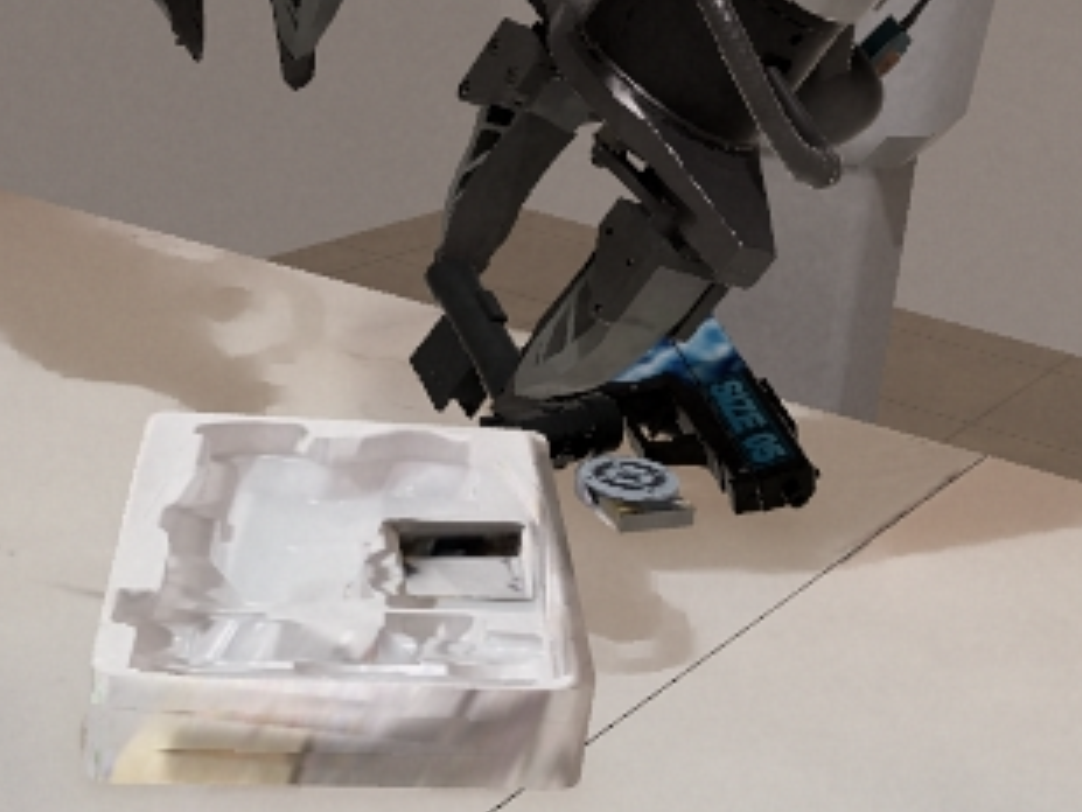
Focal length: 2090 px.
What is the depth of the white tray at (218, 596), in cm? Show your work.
Real span ≈ 15.5 cm
Edges: (105, 597), (580, 606)
Span in the image = √((580 − 105)² + (606 − 597)²) = 475 px
Distance from the camera = focal length × real span ÷ span in the image = 2090 × 15.5 ÷ 475 = 68.2 cm
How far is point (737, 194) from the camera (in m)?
0.64
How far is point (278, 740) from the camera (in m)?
0.65
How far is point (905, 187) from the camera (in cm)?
114.5
